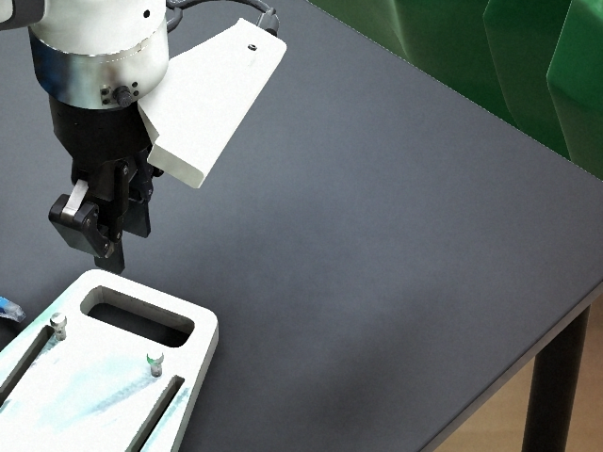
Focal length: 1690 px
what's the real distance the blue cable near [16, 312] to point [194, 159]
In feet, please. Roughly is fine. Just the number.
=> 1
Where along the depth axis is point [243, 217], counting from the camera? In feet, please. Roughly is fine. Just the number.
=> 4
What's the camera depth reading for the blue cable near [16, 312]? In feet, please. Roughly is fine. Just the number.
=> 4
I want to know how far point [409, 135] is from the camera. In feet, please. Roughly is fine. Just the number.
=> 5
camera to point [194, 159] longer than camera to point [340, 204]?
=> no
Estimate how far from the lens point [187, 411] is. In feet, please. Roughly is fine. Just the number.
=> 4
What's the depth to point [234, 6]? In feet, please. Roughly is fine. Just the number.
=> 5
